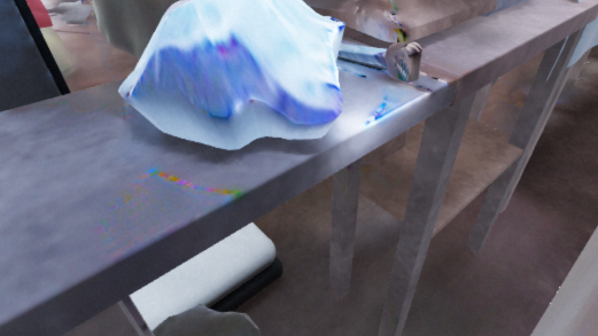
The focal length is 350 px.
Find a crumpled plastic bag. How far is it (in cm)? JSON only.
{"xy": [274, 48], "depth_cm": 28.7}
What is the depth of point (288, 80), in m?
0.281
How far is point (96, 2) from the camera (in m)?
1.646
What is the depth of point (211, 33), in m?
0.272
